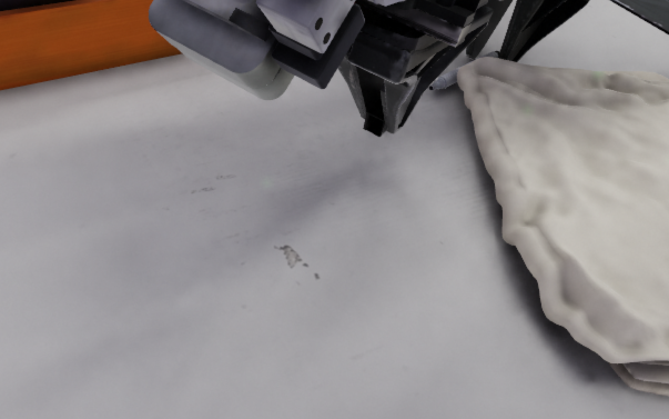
Operator: What is the distance between the camera and the point at [108, 393], in cm? Answer in a sentence.
Robot: The photo places the point at [108, 393] at a depth of 20.9 centimeters.
Operator: So how far away from us is the point at [172, 172] in this picture, in cm? Answer in a sentence.
Robot: The depth of the point at [172, 172] is 29.7 centimeters.
Operator: Range to the point at [60, 307], in cm? Answer in a sentence.
Robot: Along the camera's viewing axis, the point at [60, 307] is 23.2 centimeters out.
Operator: Let me know the depth of the point at [437, 186]. Measure in cm. Answer in a sentence.
Robot: The camera's distance to the point at [437, 186] comes out to 31.6 centimeters.
Operator: What depth does the camera see the point at [19, 40] at, in cm? Answer in a sentence.
Robot: The photo places the point at [19, 40] at a depth of 31.3 centimeters.
